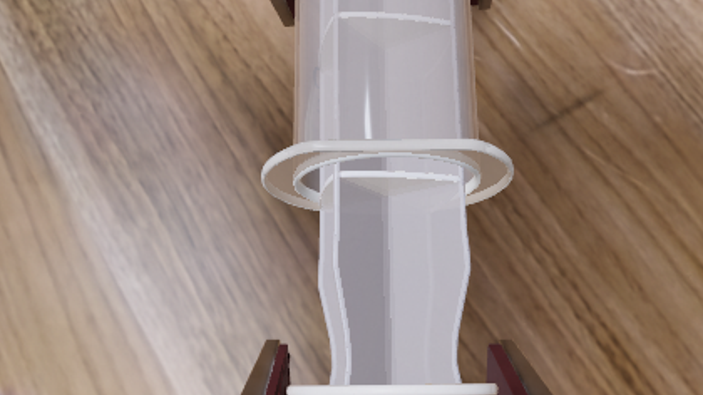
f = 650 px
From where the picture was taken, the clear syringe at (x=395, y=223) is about 162 mm away.
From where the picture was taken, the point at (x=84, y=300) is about 218 mm away.
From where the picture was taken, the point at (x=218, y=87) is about 241 mm away.
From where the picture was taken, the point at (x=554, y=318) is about 216 mm away.
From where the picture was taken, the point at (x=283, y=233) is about 225 mm away.
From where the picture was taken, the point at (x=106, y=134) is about 236 mm away.
